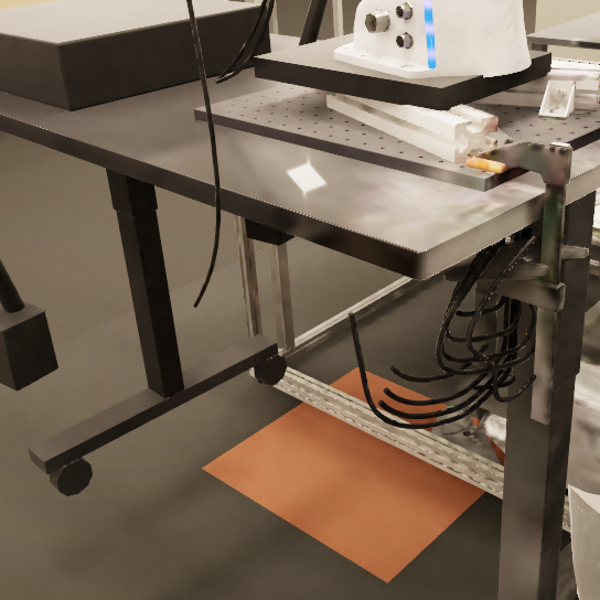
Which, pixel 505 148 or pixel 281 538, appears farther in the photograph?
pixel 281 538

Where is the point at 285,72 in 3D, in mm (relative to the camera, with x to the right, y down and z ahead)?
(-17, -263, 977)

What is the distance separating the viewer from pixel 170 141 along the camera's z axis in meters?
0.985

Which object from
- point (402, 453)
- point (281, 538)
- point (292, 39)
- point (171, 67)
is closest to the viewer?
point (171, 67)

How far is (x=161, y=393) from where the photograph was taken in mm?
1774

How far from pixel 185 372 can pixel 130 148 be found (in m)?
0.954

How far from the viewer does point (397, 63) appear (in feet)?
2.922

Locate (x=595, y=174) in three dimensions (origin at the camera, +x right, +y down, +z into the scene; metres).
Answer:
(0.286, -0.122, 0.809)

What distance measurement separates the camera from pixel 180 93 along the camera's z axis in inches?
47.36

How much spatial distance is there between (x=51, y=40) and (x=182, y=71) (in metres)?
0.193

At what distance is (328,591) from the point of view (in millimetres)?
1773

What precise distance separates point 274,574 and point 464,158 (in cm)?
127.8

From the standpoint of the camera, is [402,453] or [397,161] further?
[402,453]

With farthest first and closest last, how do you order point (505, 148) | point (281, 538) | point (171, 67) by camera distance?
1. point (281, 538)
2. point (171, 67)
3. point (505, 148)

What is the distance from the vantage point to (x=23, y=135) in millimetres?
1129

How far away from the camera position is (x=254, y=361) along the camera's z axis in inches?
75.47

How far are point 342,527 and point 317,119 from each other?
120.9 cm

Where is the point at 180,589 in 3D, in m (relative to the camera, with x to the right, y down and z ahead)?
(-0.255, 0.617, 1.813)

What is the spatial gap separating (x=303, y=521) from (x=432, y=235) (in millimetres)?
1404

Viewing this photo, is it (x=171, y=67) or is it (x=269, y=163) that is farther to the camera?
(x=171, y=67)

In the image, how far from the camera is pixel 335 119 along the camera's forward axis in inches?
38.29

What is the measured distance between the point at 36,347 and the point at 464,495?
1.211 metres

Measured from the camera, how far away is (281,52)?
1.023m
